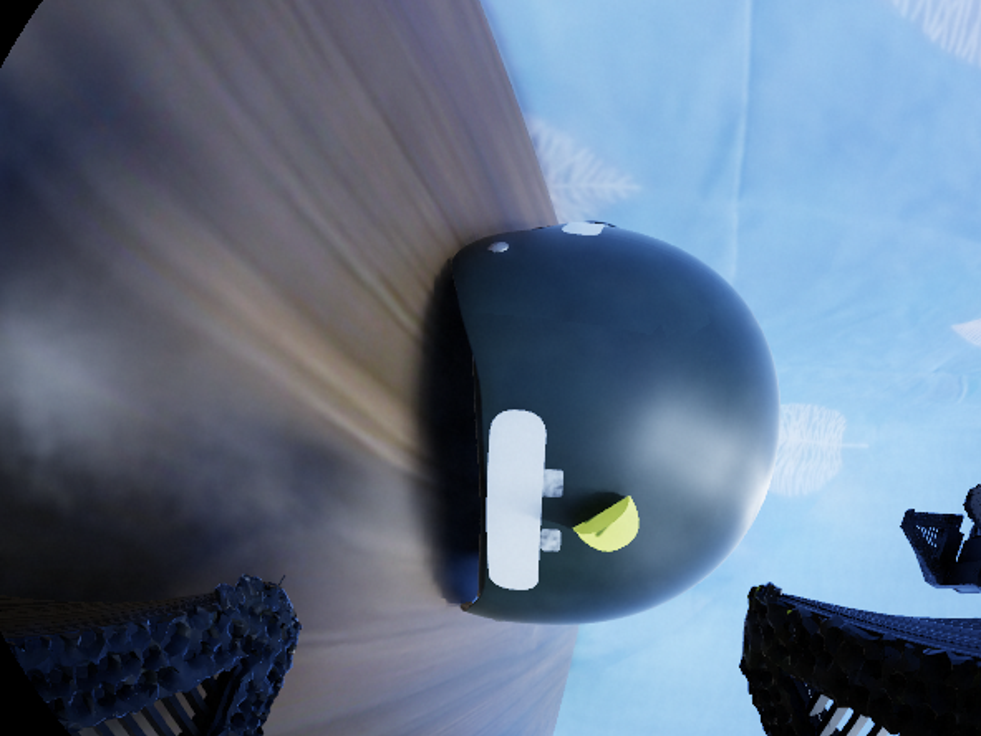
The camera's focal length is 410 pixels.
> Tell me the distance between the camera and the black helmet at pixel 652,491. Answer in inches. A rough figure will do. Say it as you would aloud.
five inches
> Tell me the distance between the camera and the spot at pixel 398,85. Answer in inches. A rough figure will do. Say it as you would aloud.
five inches
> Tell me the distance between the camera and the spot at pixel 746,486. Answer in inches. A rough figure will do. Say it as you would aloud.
five inches
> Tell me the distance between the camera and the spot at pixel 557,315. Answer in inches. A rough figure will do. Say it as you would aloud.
five inches
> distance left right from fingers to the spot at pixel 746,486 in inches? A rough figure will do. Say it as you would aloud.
right three inches
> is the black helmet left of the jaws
no
